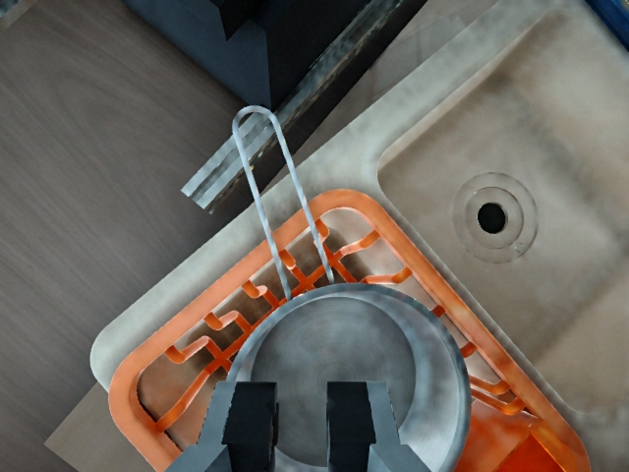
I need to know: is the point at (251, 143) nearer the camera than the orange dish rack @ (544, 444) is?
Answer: No.
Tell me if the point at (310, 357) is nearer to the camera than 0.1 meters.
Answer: No.
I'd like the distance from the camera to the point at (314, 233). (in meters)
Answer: 0.126
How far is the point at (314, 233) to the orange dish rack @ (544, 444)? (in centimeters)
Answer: 12.2
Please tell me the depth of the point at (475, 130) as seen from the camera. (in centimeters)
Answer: 20.9
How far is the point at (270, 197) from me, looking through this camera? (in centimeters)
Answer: 13.9
